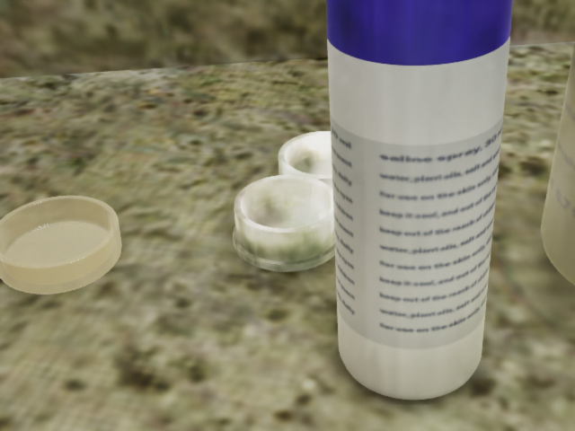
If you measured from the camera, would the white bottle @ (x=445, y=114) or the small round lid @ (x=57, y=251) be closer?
The white bottle is in front.

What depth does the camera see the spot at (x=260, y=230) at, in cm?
Estimated at 22.1 centimeters.

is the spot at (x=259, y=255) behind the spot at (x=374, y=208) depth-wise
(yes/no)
Yes

